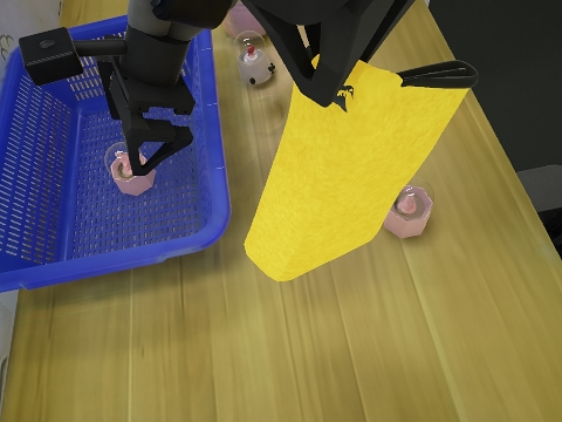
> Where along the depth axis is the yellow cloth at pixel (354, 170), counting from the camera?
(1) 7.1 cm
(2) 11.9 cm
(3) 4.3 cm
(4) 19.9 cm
(4) 19.9 cm
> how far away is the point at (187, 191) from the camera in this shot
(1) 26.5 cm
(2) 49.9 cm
(2) 49.9 cm
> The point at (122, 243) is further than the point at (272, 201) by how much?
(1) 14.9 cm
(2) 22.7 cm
(2) 22.7 cm
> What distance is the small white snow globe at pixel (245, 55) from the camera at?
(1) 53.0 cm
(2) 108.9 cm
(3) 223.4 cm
(1) 53.0 cm
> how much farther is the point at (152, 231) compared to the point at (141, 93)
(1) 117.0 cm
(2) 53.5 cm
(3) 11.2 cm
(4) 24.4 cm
(3) 11.2 cm
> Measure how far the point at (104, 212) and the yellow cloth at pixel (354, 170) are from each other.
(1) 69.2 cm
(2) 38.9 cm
(2) 38.9 cm
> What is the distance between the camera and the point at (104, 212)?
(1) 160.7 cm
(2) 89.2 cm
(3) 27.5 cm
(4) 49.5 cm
(4) 49.5 cm
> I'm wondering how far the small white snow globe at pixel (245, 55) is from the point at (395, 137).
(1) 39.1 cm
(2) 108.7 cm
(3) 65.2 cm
(1) 39.1 cm
